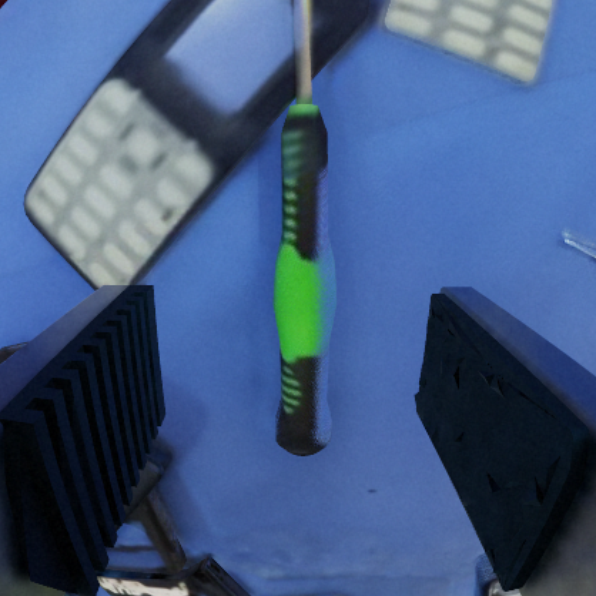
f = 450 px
In camera coordinates, the black phone located at column 191, row 70 has a depth of 11cm.
The 3D distance between the green handled screwdriver located at column 305, row 415 and the black phone located at column 191, row 70 comes to 10cm.
The estimated depth of the spot at column 49, row 575 from the camera is 3cm.
The green handled screwdriver located at column 305, row 415 sits 12cm from the camera.
The nearer to the camera, of the spot at column 466, row 298 and the spot at column 151, row 211, is the spot at column 466, row 298.
The depth of the spot at column 183, row 59 is 10cm.
